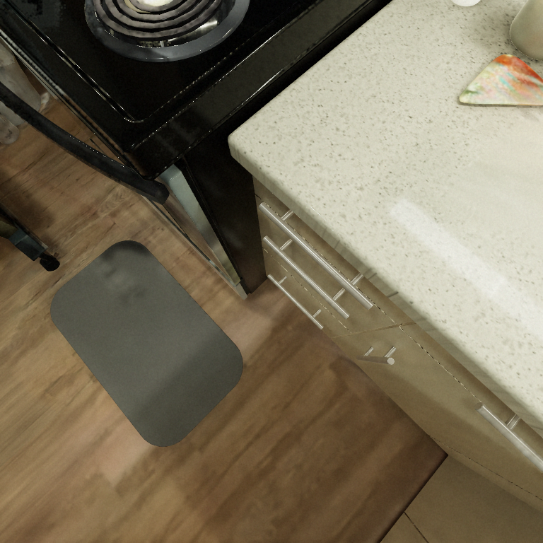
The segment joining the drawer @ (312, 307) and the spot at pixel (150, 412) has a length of 0.71 meters.
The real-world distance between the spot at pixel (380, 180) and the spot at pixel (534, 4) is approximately 0.26 meters.
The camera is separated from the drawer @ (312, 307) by 0.85 meters.
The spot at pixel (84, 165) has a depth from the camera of 1.33 meters.
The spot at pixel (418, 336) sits 0.42 meters from the camera.
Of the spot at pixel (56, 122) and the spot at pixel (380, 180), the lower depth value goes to the spot at pixel (380, 180).
